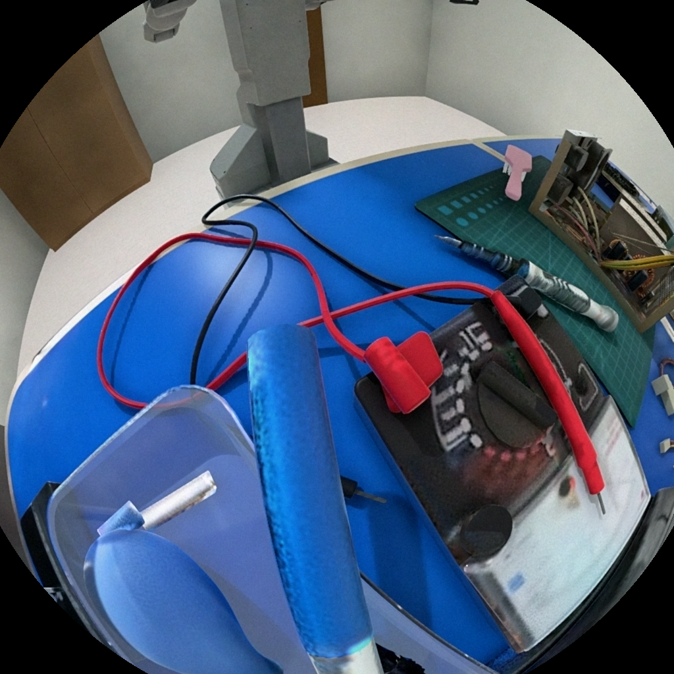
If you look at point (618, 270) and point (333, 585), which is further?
point (618, 270)

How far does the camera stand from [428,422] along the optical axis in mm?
79

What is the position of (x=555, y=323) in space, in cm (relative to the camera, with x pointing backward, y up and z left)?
(-9.2, 0.6, -9.9)

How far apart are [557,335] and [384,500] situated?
0.334ft

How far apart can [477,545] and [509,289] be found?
102 mm

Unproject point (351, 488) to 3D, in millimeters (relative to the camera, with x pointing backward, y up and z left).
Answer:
(-88, -56, -5)

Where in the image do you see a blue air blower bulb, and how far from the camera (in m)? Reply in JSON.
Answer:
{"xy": [168, 579], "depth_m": 0.048}

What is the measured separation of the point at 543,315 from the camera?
0.094 meters

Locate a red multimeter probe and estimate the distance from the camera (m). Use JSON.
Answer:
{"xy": [530, 347], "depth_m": 0.078}

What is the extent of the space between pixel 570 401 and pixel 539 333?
0.034m

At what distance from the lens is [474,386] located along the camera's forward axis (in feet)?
0.273

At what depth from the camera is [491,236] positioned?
14.9cm

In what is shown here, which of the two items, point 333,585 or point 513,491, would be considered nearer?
point 333,585

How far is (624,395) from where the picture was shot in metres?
0.094

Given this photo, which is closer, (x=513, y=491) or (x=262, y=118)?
(x=513, y=491)

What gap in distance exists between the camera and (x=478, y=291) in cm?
9.5

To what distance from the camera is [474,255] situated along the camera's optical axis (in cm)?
13.8

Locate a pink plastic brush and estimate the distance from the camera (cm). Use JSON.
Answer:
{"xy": [519, 166], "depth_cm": 17.1}

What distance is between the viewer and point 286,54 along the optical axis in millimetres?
411

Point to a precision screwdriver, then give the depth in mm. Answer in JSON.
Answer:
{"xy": [607, 318], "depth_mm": 106}

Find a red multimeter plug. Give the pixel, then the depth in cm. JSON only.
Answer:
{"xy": [413, 376], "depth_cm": 7.0}

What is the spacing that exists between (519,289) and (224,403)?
0.413ft
